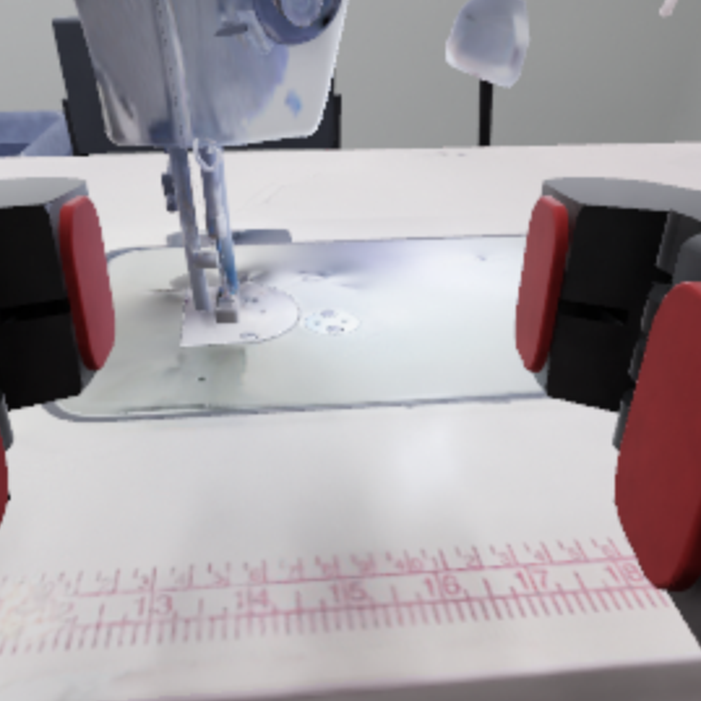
Query: Which one's further back, the point at column 566, row 282 or the point at column 381, row 155?
[a] the point at column 566, row 282 [b] the point at column 381, row 155
Result: b
Query: What is the depth value of the point at column 144, row 551?
[a] 18 centimetres [b] 10 centimetres [c] 3 centimetres [d] 6 centimetres
Result: a
Query: camera to the point at column 175, row 449 distance pls
[a] 22 centimetres [b] 10 centimetres
Result: a
Query: How far off is the point at column 175, row 449 from the point at column 566, row 282?
[a] 3 centimetres [b] 5 centimetres [c] 9 centimetres [d] 14 centimetres
Result: d
Query: Can you tell how far the point at column 564, row 368 is from the camera?
[a] 14 centimetres [b] 7 centimetres
Result: a
